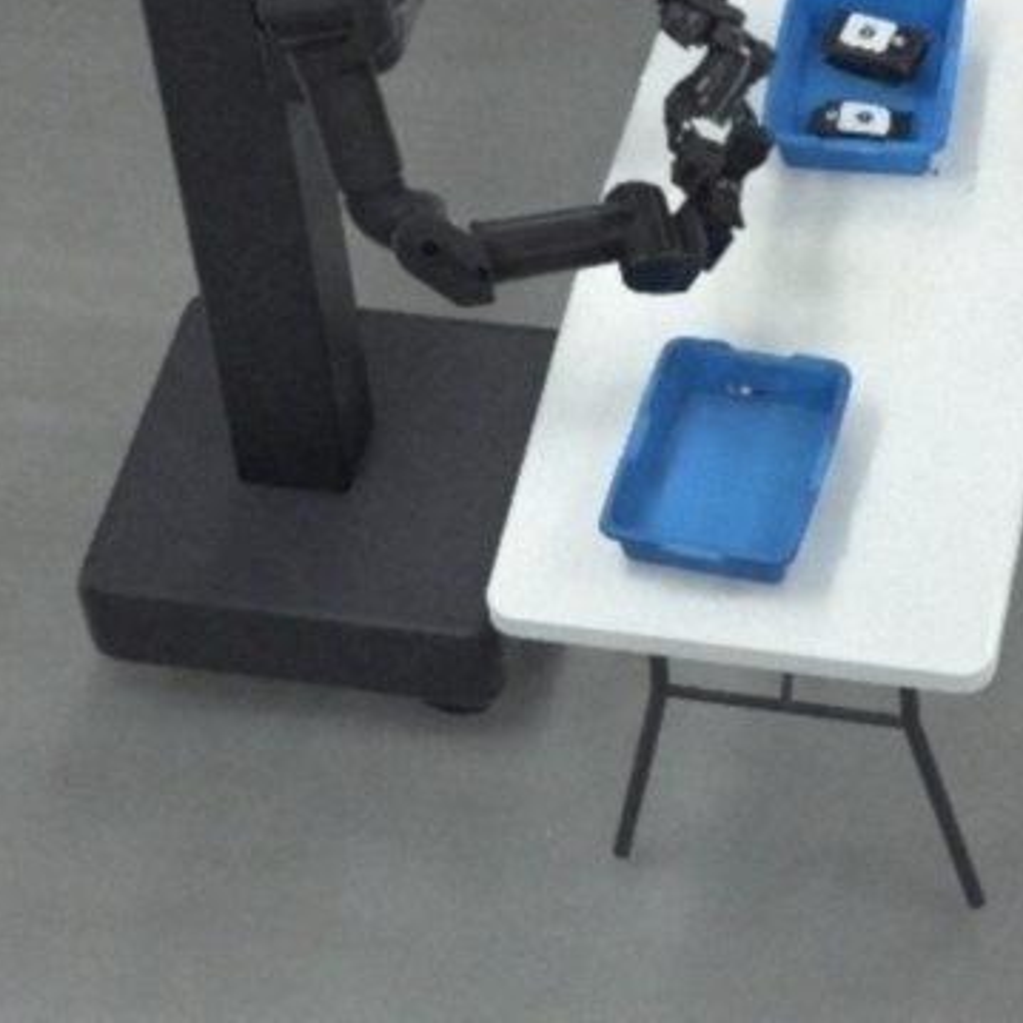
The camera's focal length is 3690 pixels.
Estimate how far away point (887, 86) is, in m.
4.871
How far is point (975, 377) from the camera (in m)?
4.526
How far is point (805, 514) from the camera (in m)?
4.287
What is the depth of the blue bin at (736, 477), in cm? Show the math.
True size ≈ 24.5 cm
Edges: (633, 426), (820, 489)
Size in pixels = √((820 - 633)² + (489 - 426)²) = 197 px
Distance from the camera = focal length × true size / size in pixels = 3690 × 24.5 / 197 = 458.9 cm
